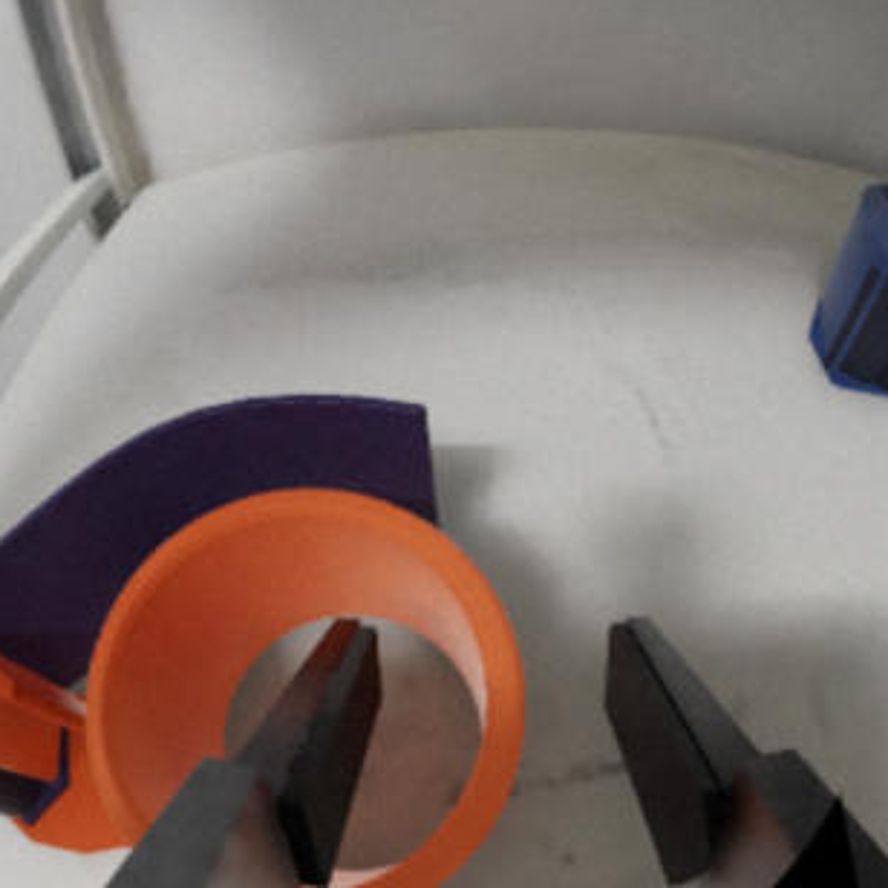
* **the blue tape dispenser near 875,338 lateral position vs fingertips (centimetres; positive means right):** 15
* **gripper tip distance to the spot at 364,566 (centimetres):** 3
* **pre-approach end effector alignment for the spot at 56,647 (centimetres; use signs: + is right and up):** -11, -1
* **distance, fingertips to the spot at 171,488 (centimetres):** 8
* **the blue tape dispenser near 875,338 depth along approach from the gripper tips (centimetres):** 9
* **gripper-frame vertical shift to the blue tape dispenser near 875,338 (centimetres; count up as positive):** 7
